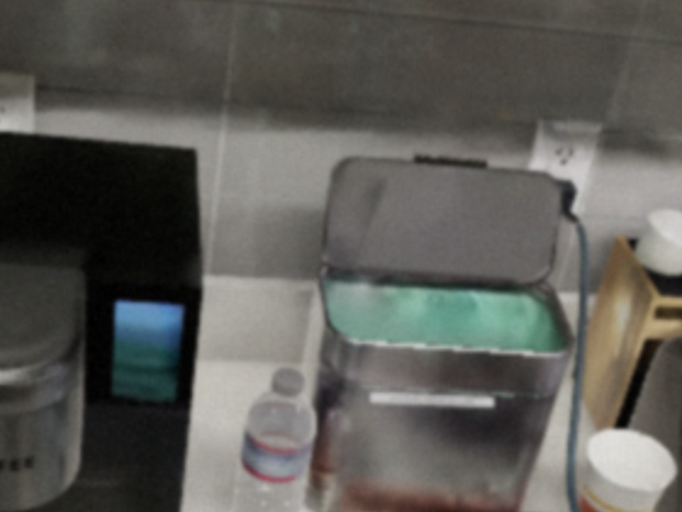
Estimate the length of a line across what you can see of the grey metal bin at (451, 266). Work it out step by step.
True span ≈ 25.2 cm
Opposite edges: (307, 336), (574, 336)
Span in the image = 574 - 307 = 267 px
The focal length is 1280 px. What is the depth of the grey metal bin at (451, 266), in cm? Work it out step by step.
Depth = focal length * true span / span in the image = 1280 * 25.2 / 267 = 120.8 cm
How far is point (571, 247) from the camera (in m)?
1.441
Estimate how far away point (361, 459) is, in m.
1.225
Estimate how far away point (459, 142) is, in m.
1.335
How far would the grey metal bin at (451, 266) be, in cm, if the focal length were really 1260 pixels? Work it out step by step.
Depth = focal length * true span / span in the image = 1260 * 25.2 / 267 = 118.9 cm
